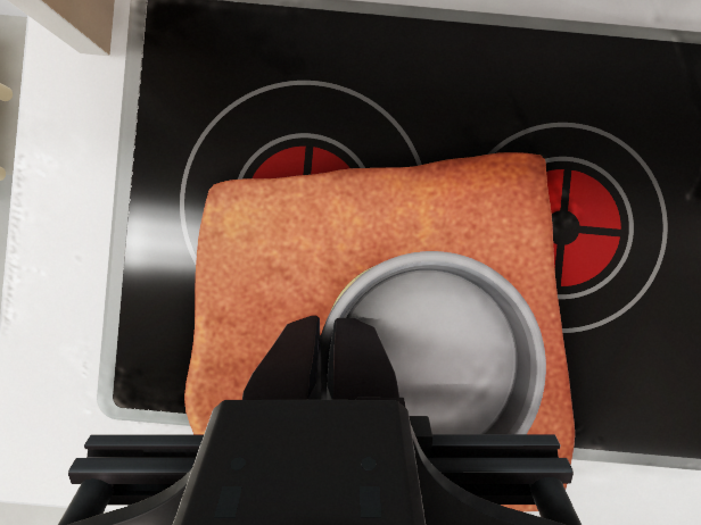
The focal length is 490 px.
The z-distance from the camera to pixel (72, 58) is 21.9 centimeters.
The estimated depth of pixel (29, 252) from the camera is 21.9 centimeters.
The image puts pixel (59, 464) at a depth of 22.0 centimeters.
